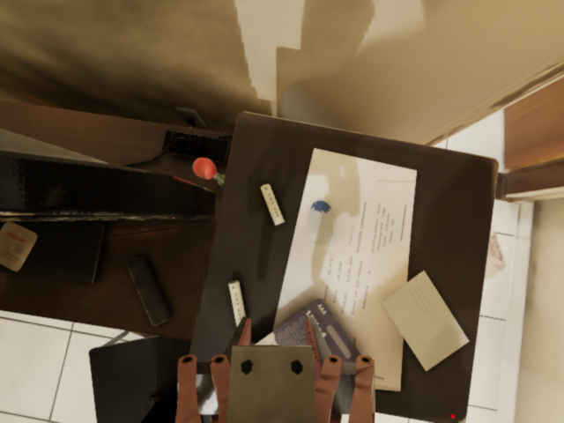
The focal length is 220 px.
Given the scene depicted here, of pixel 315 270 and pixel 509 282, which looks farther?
pixel 509 282

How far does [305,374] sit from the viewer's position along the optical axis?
7.2 centimetres

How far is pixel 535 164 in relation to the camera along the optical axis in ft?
3.374

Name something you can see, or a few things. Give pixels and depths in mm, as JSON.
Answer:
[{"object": "white paper", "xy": [366, 241], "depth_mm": 234}, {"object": "white battery", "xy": [234, 285], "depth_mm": 222}, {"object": "black television", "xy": [35, 186], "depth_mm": 115}, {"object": "dark grey remote", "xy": [157, 300], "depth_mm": 440}]

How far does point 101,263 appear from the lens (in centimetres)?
46.0

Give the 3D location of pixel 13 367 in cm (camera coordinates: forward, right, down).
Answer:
(110.5, -133.1, 77.6)

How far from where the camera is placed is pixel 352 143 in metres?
0.243

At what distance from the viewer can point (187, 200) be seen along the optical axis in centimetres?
29.8

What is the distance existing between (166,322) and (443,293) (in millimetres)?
479

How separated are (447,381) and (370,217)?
0.591ft

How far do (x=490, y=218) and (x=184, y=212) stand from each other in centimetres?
35.2

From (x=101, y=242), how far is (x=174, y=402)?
662mm

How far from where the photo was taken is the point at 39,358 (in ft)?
3.638

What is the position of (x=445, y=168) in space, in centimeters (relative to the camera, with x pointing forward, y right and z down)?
(24.1, 17.7, -4.6)

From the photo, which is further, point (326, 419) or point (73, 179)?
point (73, 179)

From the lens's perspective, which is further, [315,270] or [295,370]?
[315,270]

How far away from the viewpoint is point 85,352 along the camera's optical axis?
1.111m

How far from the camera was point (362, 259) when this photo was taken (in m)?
0.232
